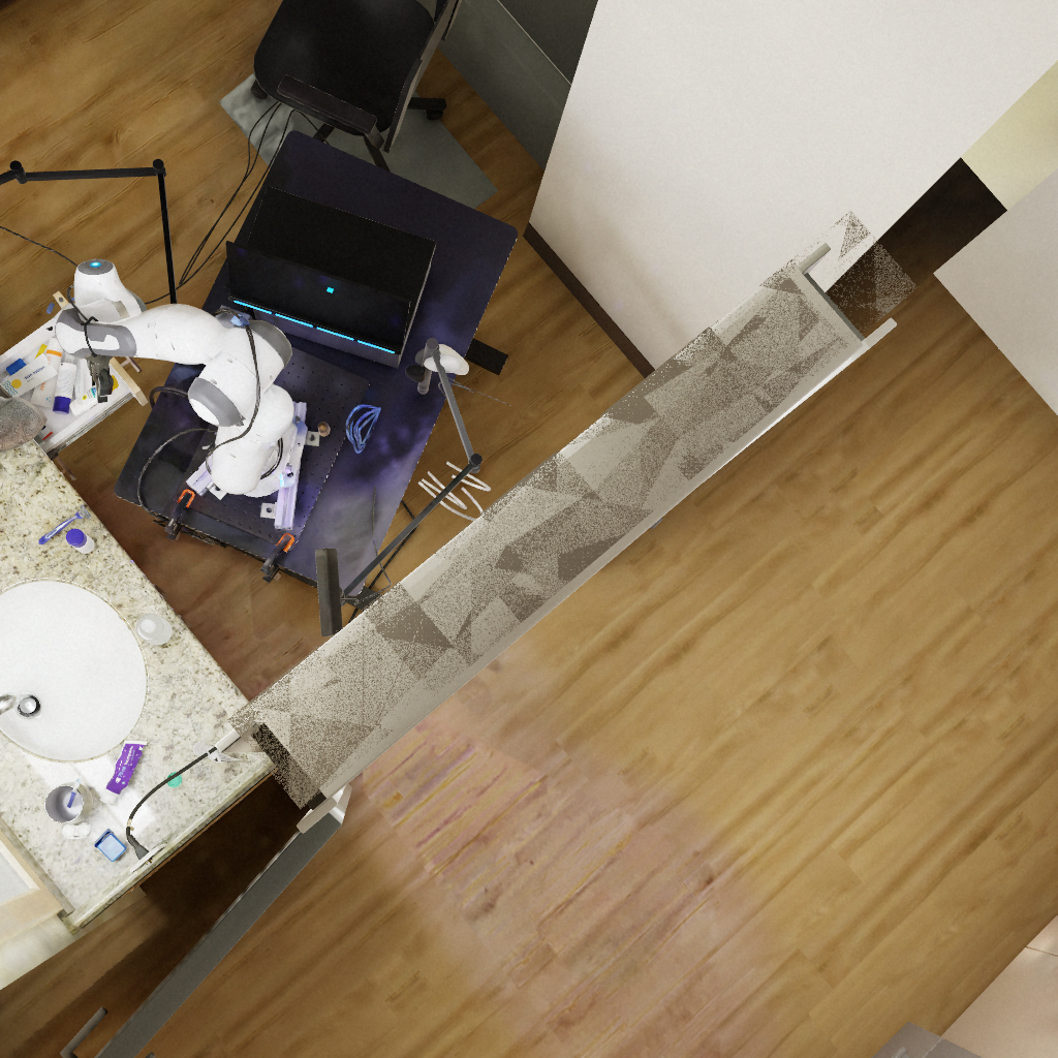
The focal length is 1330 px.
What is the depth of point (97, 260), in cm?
268.2
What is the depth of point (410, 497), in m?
3.91
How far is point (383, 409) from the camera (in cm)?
321.8
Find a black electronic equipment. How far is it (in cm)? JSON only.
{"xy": [306, 275], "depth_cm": 290.8}
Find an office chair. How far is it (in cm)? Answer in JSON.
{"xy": [356, 93], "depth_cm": 359.3}
